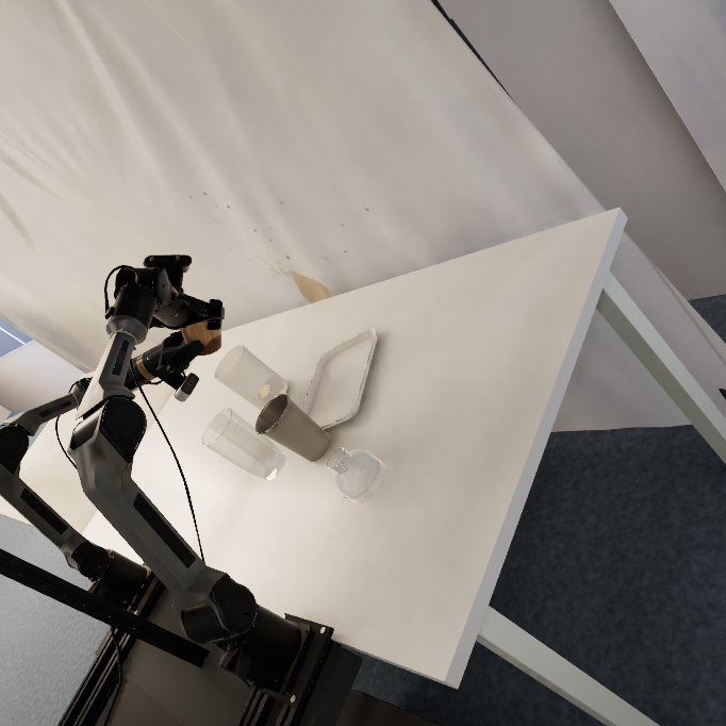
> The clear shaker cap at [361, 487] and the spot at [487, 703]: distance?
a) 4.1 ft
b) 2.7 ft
b
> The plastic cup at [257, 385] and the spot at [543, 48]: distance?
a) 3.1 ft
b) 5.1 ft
a
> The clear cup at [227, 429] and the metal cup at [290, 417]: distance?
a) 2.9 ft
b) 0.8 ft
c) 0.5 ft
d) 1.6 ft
c
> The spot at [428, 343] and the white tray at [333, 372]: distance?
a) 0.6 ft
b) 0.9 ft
b
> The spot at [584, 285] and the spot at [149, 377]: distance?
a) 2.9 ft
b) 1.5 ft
a
